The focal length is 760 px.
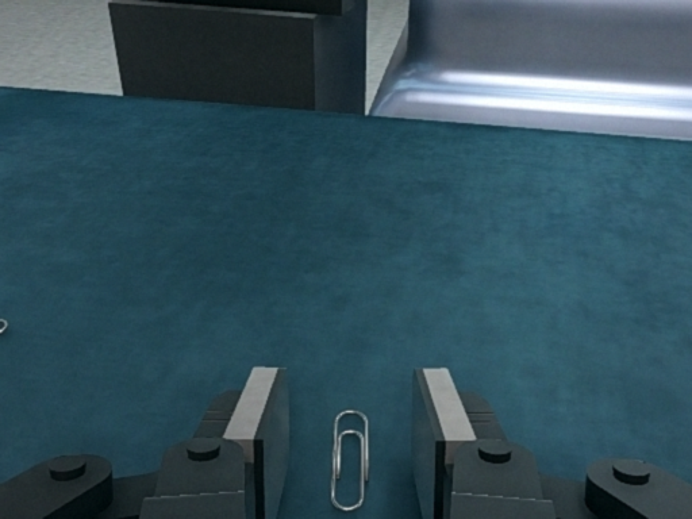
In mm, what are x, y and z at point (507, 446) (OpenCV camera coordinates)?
(24, 28, 113)

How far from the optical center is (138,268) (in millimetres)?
228

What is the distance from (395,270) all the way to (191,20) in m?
0.322

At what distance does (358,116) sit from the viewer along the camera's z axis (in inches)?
12.87

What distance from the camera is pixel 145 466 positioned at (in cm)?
16.3

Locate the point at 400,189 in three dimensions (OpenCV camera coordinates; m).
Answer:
(0.020, -0.025, 0.270)

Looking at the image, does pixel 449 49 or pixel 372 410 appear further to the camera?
pixel 449 49

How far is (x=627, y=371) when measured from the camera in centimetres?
18.9

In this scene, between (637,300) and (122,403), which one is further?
(637,300)

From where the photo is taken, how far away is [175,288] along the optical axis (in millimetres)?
219

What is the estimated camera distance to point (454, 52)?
48.4 cm

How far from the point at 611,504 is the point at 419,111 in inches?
15.70

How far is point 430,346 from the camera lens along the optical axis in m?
0.197

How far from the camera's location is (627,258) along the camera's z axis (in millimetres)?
233

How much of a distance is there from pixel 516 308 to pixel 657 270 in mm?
50

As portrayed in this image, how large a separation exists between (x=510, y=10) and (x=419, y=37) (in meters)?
0.060

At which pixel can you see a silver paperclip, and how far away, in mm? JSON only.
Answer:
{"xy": [362, 454], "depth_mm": 164}

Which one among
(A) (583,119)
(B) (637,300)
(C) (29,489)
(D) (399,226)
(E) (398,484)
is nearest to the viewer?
(C) (29,489)
